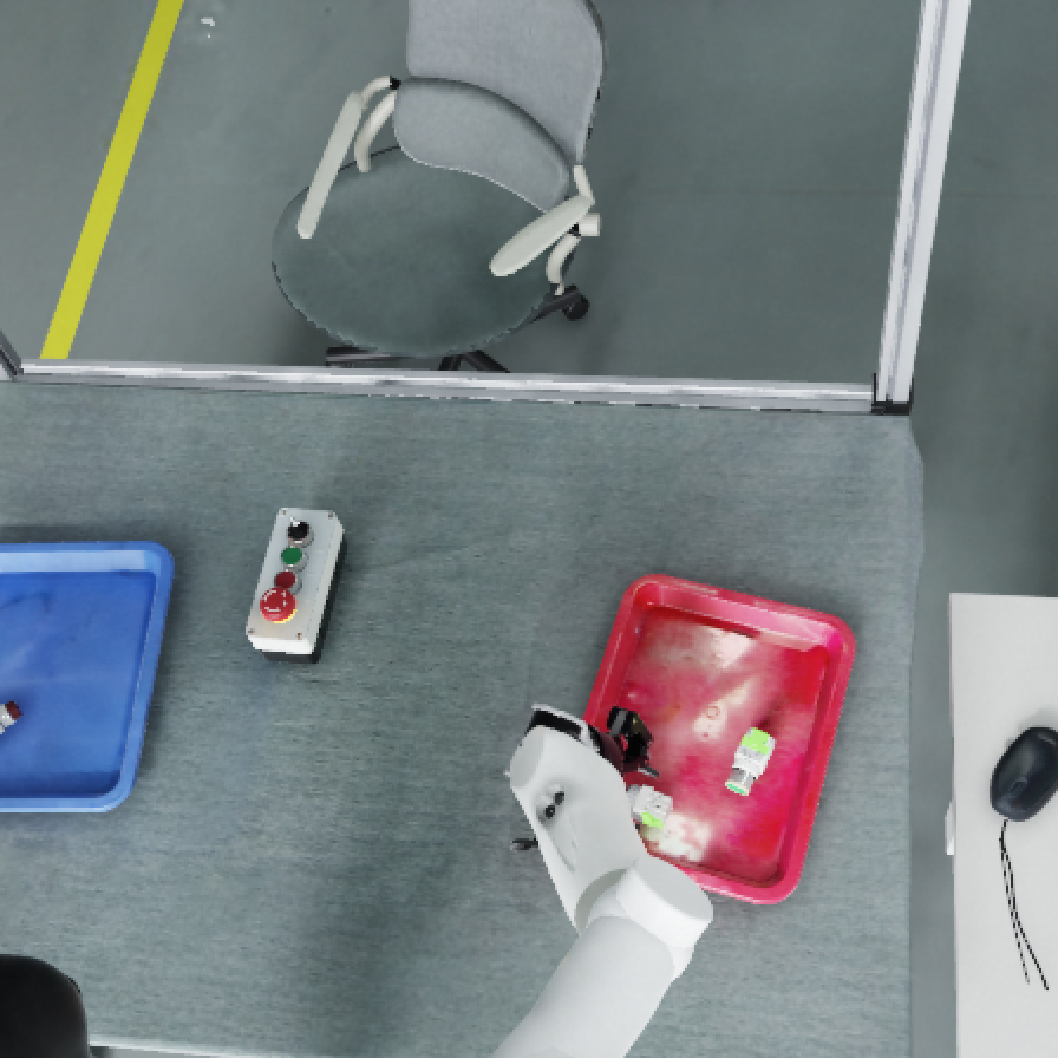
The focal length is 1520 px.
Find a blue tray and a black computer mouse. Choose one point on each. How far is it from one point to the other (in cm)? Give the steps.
Blue tray: at (43, 652), depth ≈ 171.9 cm
Black computer mouse: at (1014, 773), depth ≈ 164.6 cm
Gap in the image plane ≈ 108.1 cm
Depth gap = 171.9 - 164.6 = 7.3 cm
Distance = √(gap in the image plane² + depth gap²) = √(108.1² + 7.3²) = 108.3 cm
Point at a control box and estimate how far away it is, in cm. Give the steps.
Pixel: (308, 534)
Opposite edges: (278, 660), (316, 510)
Size in pixels = √((316 - 278)² + (660 - 510)²) = 155 px
Physical size ≈ 17.1 cm
Distance from the camera = focal length · physical size / size in pixels = 1520 · 17.1 / 155 = 167.7 cm
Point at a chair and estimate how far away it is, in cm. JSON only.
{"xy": [492, 164], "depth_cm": 220.0}
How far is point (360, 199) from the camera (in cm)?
242.1
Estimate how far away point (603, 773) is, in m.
1.28
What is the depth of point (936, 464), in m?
2.58
